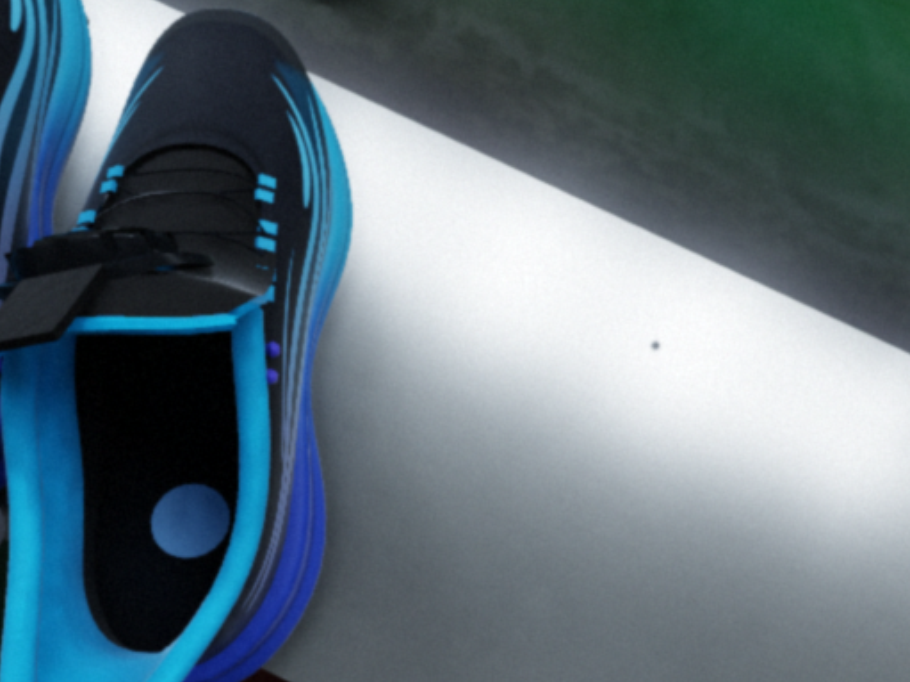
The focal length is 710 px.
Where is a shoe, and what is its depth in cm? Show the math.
Location: (207, 186)
Endpoints: (0, 385), (311, 412)
Apparent span = sqrt((311 - 0)^2 + (412 - 385)^2) = 312 px
Actual span: about 10.2 cm
Distance from the camera = focal length * actual span / apparent span = 710 * 10.2 / 312 = 23.2 cm
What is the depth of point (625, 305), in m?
0.33
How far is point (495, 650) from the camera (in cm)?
28.1
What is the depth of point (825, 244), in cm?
34.3
